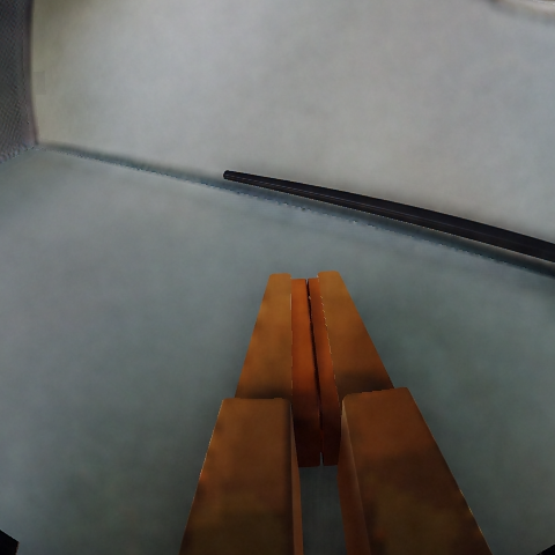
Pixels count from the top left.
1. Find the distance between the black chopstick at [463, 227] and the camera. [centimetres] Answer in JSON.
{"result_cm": 10.8}
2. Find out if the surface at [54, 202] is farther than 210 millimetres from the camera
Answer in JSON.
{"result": false}
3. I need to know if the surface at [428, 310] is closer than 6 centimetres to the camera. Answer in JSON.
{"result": false}
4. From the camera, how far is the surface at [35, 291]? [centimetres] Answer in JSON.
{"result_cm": 8.8}
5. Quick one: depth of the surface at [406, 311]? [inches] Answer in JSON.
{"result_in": 3.9}
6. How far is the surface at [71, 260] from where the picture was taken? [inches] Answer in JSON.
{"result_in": 4.0}
